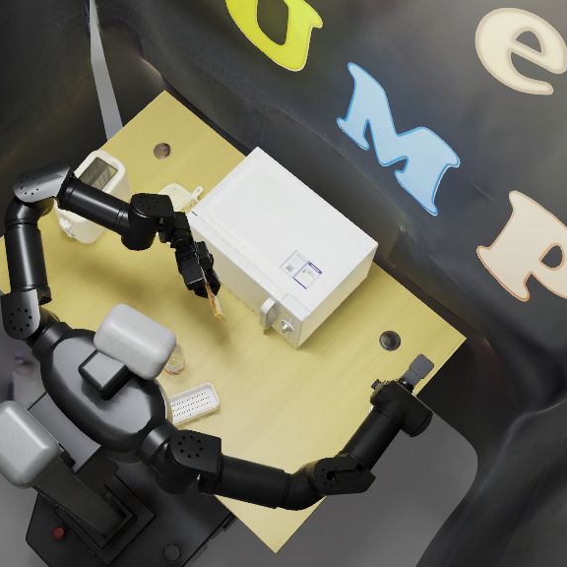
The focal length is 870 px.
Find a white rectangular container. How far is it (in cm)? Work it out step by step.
Position in the image: (195, 406)
Opposite edges: (187, 390), (198, 417)
Size in the image = sqrt((198 - 187)**2 + (417 - 390)**2) = 29 px
True size ~ 7.8 cm
Depth = focal length * true size / size in the image = 870 * 7.8 / 29 = 234.0 cm
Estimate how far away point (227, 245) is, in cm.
232.4
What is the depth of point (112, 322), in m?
1.74
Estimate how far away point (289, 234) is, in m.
2.32
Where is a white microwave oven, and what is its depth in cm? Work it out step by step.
Position in the image: (306, 236)
Opposite edges: (216, 186), (339, 304)
Size in the image = sqrt((339 - 216)**2 + (304 - 186)**2) = 170 px
True size ~ 46.8 cm
Depth = focal length * true size / size in the image = 870 * 46.8 / 170 = 239.5 cm
